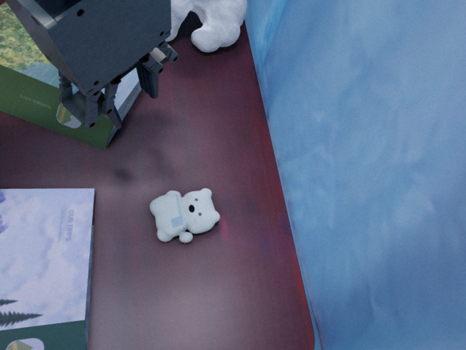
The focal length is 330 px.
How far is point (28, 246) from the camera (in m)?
0.325
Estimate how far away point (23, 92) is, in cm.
37.6
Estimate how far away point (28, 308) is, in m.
0.301
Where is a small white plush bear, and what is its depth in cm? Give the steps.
Pixel: (192, 213)
Edge pixels: (155, 222), (214, 207)
Size in the image = sqrt((214 - 155)^2 + (222 - 207)^2) = 61 px
Physical size: about 6.7 cm
Depth = focal length * physical size / size in the image = 330 * 6.7 / 61 = 36.2 cm
